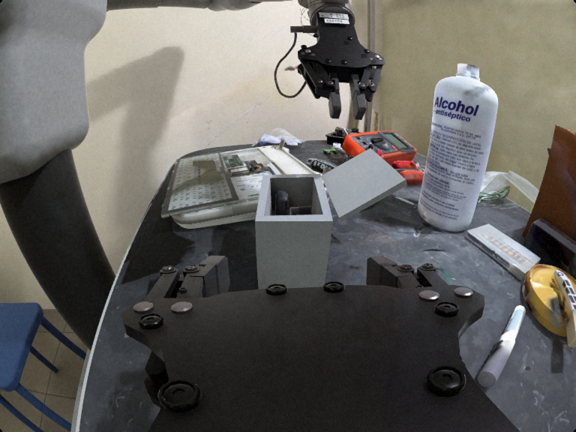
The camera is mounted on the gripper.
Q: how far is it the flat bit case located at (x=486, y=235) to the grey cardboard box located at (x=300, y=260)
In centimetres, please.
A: roughly 25.6cm
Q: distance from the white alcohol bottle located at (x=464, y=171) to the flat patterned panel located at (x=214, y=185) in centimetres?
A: Roughly 32.0cm.
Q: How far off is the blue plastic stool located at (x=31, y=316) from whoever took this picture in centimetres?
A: Roughly 38.2cm from the viewpoint.
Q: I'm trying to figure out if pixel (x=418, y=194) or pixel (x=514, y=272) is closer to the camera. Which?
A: Pixel (x=514, y=272) is the nearer one.
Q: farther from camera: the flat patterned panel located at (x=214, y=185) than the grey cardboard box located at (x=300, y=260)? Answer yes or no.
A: yes
